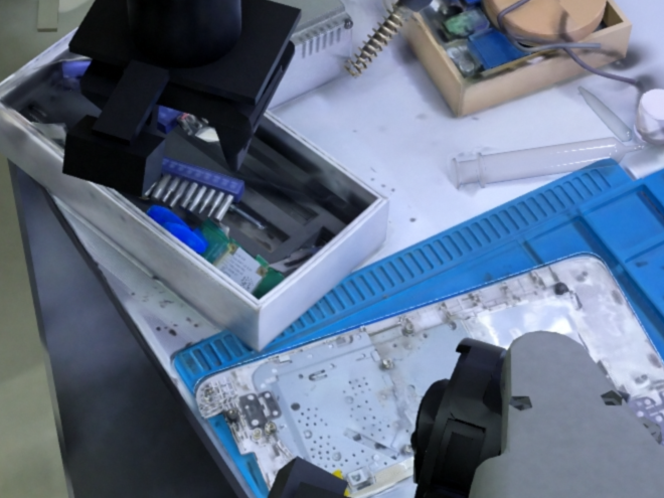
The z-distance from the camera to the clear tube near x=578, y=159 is 109.9 cm.
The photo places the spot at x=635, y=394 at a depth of 101.7 cm.
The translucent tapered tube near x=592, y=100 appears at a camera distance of 114.1 cm.
